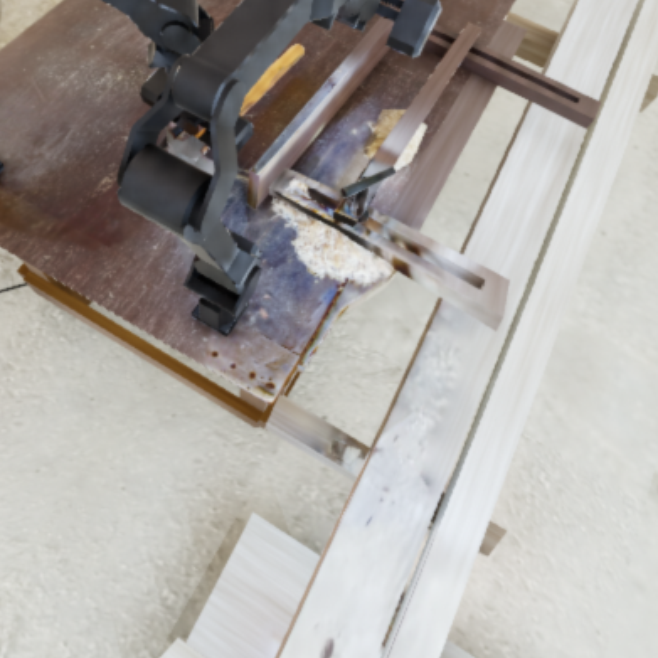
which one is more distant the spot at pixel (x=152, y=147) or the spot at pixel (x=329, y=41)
Farther: the spot at pixel (x=329, y=41)

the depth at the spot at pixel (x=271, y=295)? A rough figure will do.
Roughly 79 cm from the viewpoint.

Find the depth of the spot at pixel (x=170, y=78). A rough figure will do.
Depth: 36 cm.

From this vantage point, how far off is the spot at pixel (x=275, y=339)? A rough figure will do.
About 76 cm from the camera.

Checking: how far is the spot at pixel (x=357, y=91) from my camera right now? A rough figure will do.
Close to 101 cm.

